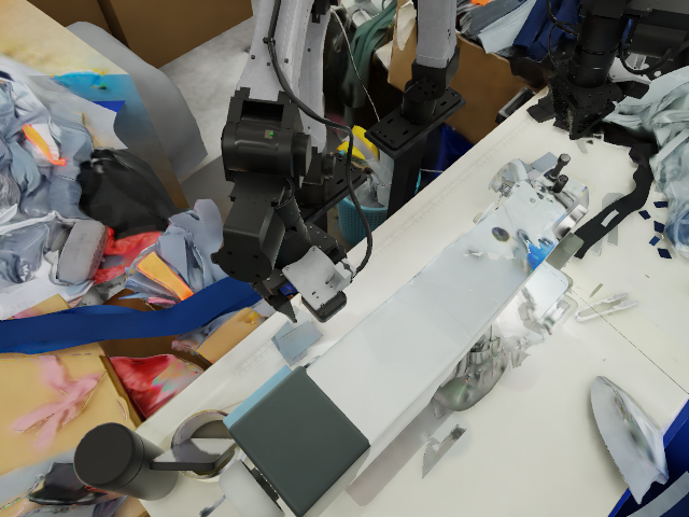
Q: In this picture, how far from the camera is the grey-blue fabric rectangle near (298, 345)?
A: about 779 mm
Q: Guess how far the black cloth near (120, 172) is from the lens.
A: about 1083 mm
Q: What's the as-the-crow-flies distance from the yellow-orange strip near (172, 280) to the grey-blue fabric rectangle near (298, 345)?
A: about 233 mm
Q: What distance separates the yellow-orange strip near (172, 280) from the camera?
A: about 824 mm
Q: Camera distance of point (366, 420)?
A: about 506 mm
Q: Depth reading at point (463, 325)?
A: about 559 mm
